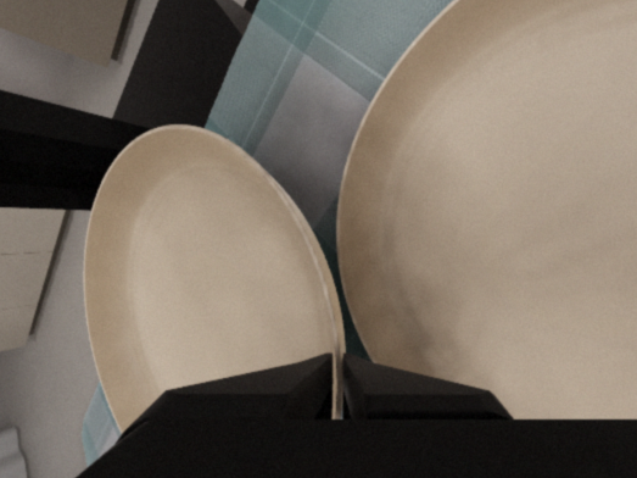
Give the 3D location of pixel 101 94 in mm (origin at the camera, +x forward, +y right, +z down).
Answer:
(1422, -937, -634)

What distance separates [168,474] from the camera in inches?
1.21

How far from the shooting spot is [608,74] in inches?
3.95

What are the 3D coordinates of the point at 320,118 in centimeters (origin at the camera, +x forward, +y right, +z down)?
(18.3, 0.3, -7.3)

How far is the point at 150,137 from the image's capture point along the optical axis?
15.9cm

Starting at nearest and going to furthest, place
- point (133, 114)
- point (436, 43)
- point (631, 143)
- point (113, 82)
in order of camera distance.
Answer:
1. point (631, 143)
2. point (436, 43)
3. point (133, 114)
4. point (113, 82)

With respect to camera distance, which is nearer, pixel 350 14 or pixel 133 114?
pixel 350 14

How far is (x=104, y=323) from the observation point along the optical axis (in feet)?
0.719

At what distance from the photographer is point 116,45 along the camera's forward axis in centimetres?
128.3

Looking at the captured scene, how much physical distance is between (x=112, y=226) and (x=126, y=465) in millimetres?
211

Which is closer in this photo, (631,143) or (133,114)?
(631,143)

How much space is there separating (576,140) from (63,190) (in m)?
0.647

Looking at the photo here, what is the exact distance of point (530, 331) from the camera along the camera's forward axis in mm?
117

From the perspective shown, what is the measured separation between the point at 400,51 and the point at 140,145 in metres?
0.143

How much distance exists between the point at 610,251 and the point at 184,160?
0.199 meters

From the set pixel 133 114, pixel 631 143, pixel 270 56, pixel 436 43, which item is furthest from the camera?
pixel 133 114

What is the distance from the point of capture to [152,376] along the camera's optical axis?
216mm

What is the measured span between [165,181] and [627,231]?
22.3 centimetres

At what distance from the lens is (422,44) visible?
0.392 ft

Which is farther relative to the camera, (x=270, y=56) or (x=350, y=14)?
(x=270, y=56)

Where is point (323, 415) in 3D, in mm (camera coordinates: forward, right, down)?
(92, 2, 55)

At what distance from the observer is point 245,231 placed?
15.7 centimetres

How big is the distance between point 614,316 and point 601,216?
0.123ft
